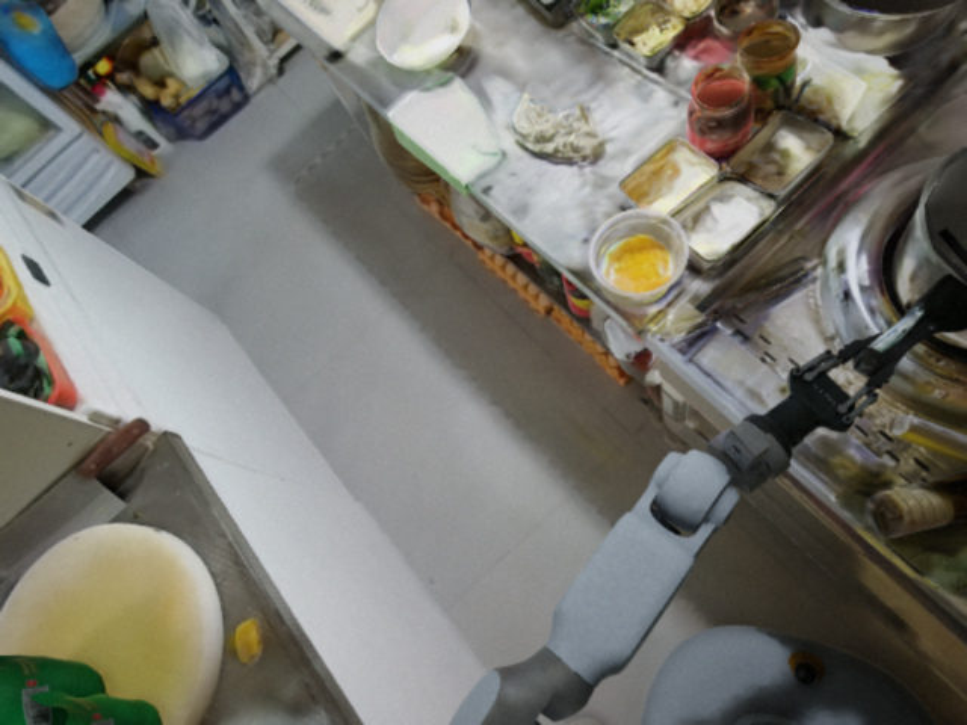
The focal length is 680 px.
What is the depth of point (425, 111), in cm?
130.8
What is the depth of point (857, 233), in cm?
101.7
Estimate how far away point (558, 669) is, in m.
0.731
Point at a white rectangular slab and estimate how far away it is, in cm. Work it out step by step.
Pixel: (447, 139)
Edges: (424, 162), (478, 108)
Apparent span = sqrt((478 - 424)^2 + (162 - 108)^2) = 76 px
True span: about 14.4 cm
Depth = focal length * true span / apparent span = 680 * 14.4 / 76 = 128.8 cm
